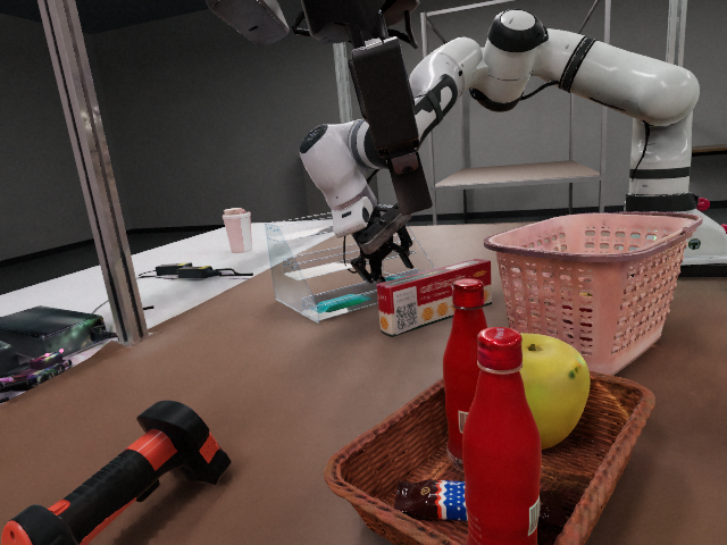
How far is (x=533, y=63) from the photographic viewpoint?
101.7 centimetres

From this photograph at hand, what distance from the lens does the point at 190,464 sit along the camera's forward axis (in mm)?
462

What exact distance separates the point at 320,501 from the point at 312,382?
24.6 cm

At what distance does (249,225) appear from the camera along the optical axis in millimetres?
1721

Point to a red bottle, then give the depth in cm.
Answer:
[489,444], 30.5 cm

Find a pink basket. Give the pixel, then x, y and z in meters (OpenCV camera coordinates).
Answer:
[617, 341], at (0.313, 0.085, 0.587)

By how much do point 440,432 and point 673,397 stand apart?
29.1 centimetres

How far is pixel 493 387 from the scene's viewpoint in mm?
303

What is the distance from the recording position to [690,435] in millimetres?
491

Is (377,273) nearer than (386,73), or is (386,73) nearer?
(386,73)

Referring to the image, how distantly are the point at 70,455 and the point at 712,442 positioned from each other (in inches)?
27.57

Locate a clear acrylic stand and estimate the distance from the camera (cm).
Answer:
(283, 259), 100.2 cm

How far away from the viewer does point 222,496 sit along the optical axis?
46.6 cm

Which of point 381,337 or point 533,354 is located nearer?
point 533,354

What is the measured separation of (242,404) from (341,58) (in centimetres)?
158.0

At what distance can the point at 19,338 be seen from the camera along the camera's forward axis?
88.1 centimetres

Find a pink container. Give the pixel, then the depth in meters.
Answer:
(239, 243), 1.708 meters

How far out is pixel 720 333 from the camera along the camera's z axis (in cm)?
71.6

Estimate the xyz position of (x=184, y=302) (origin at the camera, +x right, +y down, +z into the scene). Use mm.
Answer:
(-437, 73, 1161)

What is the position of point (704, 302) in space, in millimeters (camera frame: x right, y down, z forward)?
(603, 53, 841)

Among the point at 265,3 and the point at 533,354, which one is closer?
the point at 265,3
